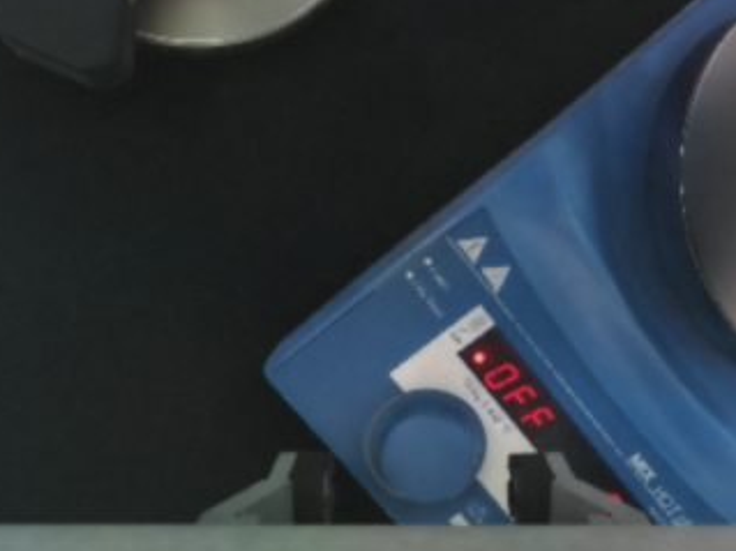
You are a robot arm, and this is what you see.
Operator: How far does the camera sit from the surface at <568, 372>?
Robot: 19.6 centimetres
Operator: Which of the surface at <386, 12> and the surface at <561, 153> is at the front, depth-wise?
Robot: The surface at <561, 153>
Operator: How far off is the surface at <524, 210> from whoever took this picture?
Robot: 18.7 centimetres
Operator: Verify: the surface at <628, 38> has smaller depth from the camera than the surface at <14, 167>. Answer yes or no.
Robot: No
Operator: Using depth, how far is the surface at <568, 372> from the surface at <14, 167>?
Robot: 21.0 centimetres
